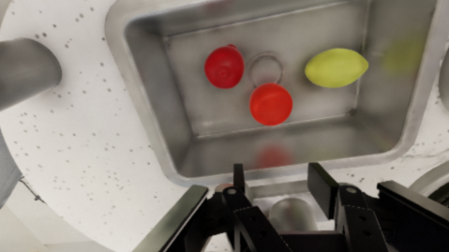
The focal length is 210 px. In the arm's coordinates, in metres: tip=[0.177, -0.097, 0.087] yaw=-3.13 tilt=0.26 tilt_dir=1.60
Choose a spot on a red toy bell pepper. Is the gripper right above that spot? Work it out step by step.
Red toy bell pepper: at (220, 68)
Spot straight below the gripper: (261, 122)
Gap right in the picture ≈ -0.041 m
Gap up in the picture ≈ 0.064 m
Picture right, in the arm's axes = (cos(yaw), sin(yaw)) = (cos(-3.13), sin(-3.13)) = (-1.000, -0.012)
Picture up, in the arm's axes = (-sin(yaw), cos(yaw)) = (0.012, -1.000)
Move = gap right * picture right + gap up * picture up = -0.041 * (-1.000, -0.012) + 0.064 * (0.012, -1.000) = (0.042, -0.064) m
Target = tip + move = (0.177, -0.097) + (0.042, -0.064) = (0.219, -0.161) m
Length of the move = sqrt(0.042^2 + (-0.064)^2) = 0.077 m
Lined up (within 0.02 m)? 0.077 >= 0.02, so no
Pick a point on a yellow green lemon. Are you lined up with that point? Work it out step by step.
Yellow green lemon: at (336, 75)
Spot straight below the gripper: (261, 122)
Gap right in the picture ≈ 0.072 m
Gap up in the picture ≈ 0.050 m
Picture right, in the arm's axes = (cos(yaw), sin(yaw)) = (cos(-3.13), sin(-3.13)) = (-1.000, -0.012)
Picture up, in the arm's axes = (-sin(yaw), cos(yaw)) = (0.012, -1.000)
Move = gap right * picture right + gap up * picture up = 0.072 * (-1.000, -0.012) + 0.050 * (0.012, -1.000) = (-0.071, -0.051) m
Target = tip + move = (0.177, -0.097) + (-0.071, -0.051) = (0.106, -0.148) m
Length of the move = sqrt((-0.071)^2 + (-0.051)^2) = 0.087 m
Lined up (within 0.02 m)? 0.087 >= 0.02, so no
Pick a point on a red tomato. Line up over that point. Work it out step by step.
Red tomato: at (265, 100)
Spot straight below the gripper: (261, 122)
Gap right in the picture ≈ 0.003 m
Gap up in the picture ≈ 0.027 m
Picture right, in the arm's axes = (cos(yaw), sin(yaw)) = (cos(-3.13), sin(-3.13)) = (-1.000, -0.012)
Picture up, in the arm's axes = (-sin(yaw), cos(yaw)) = (0.012, -1.000)
Move = gap right * picture right + gap up * picture up = 0.003 * (-1.000, -0.012) + 0.027 * (0.012, -1.000) = (-0.003, -0.027) m
Target = tip + move = (0.177, -0.097) + (-0.003, -0.027) = (0.174, -0.124) m
Length of the move = sqrt((-0.003)^2 + (-0.027)^2) = 0.027 m
Lined up to begin with (within 0.02 m)? 0.027 >= 0.02, so no
